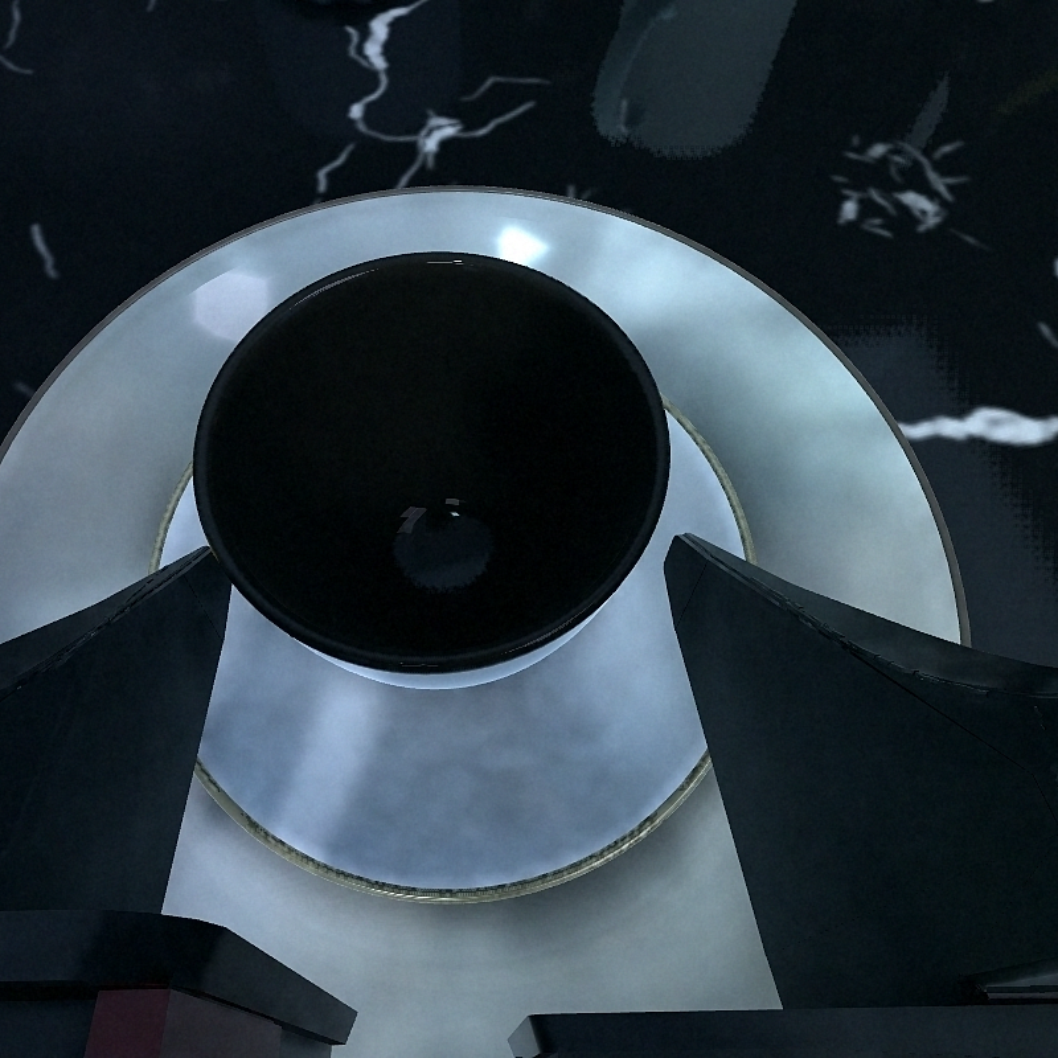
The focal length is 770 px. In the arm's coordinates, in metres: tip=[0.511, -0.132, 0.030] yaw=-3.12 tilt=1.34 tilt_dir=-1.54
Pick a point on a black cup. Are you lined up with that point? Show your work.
Black cup: at (431, 427)
Going straight down, the gripper lands at: (450, 603)
Offset right in the image ≈ -0.003 m
Offset up in the image ≈ 0.036 m
Image right, in the arm's axes = (cos(yaw), sin(yaw)) = (cos(-3.12), sin(-3.12)) = (-1.000, -0.022)
Image up, in the arm's axes = (-sin(yaw), cos(yaw)) = (0.022, -1.000)
Move = offset right · image right + offset up · image up = -0.003 · (-1.000, -0.022) + 0.036 · (0.022, -1.000) = (0.004, -0.036) m
Target = tip + move = (0.511, -0.132) + (0.004, -0.036) = (0.515, -0.168) m
Distance to move = √(0.004² + (-0.036)²) = 0.036 m
Lined up (within 0.02 m)? 0.036 ≥ 0.02, so no
